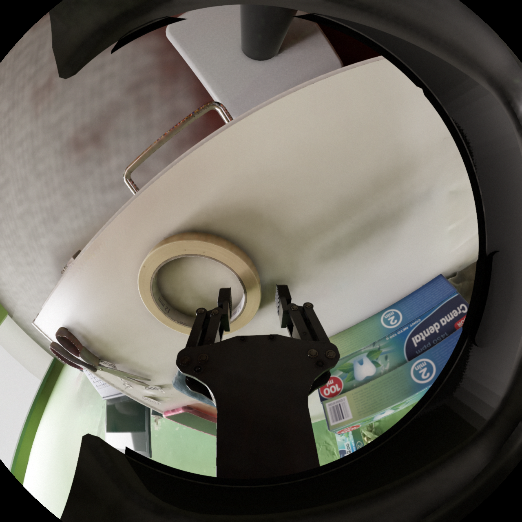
Operator: Depth reading at point (x=363, y=61)? In metres, please. Leave out the unit.
Robot: 0.115
Operator: Tell me how much farther the gripper must advance to line up with point (x=106, y=363). In metres, please. Leave out the unit.
Robot: 0.011
Operator: What is the distance that the fingertips are from point (x=246, y=259)? In metres, please. Leave out the unit.
Robot: 0.028
